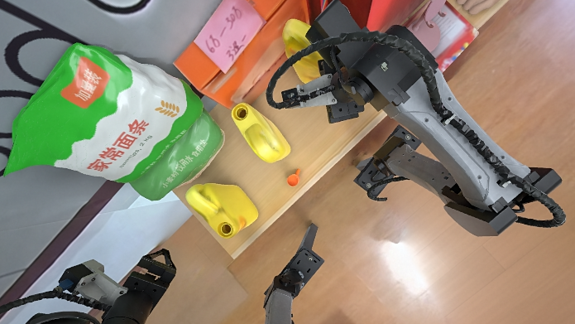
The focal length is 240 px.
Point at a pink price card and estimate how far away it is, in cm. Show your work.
Position in the image: (215, 36)
Edge pixels: (208, 56), (249, 4)
Size in pixels = sqrt((249 - 208)^2 + (56 - 4)^2) = 66 px
Actual size: about 13.1 cm
Distance = focal length * actual size / size in pixels = 240 * 13.1 / 66 = 47.6 cm
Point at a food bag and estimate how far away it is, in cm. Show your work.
Position in the image: (186, 157)
Edge pixels: (145, 198), (217, 125)
Size in pixels = sqrt((217 - 145)^2 + (198 - 125)^2) = 103 px
Actual size: about 25.4 cm
Distance = focal length * actual size / size in pixels = 240 * 25.4 / 103 = 59.2 cm
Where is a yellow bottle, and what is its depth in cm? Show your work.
Position in the image: (224, 207)
Edge pixels: (203, 184), (245, 227)
Size in pixels = sqrt((245 - 203)^2 + (227 - 184)^2) = 60 px
Actual size: about 15.3 cm
Distance = focal length * actual size / size in pixels = 240 * 15.3 / 60 = 61.2 cm
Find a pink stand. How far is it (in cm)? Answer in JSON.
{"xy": [418, 28], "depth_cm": 68.0}
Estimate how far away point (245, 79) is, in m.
0.62
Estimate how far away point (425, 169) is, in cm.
45.5
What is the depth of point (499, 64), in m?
1.30
